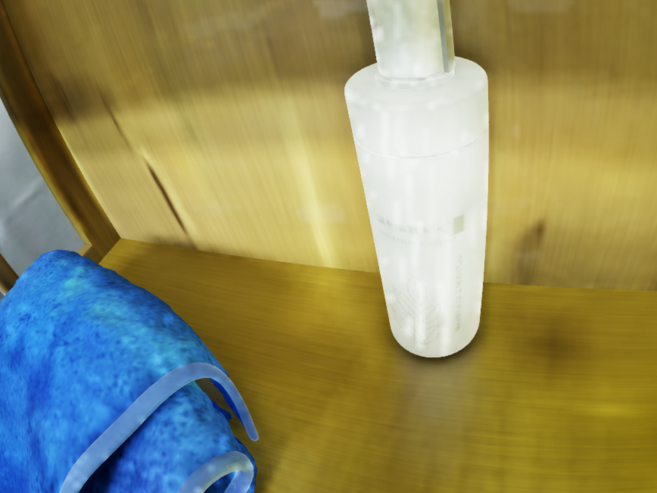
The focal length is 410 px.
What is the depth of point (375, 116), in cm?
12.2
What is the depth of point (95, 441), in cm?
9.4
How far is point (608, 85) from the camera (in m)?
0.138
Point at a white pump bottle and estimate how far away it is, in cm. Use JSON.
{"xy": [439, 258], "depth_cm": 15.2}
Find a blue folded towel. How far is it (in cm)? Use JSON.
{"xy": [88, 423], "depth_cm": 9.9}
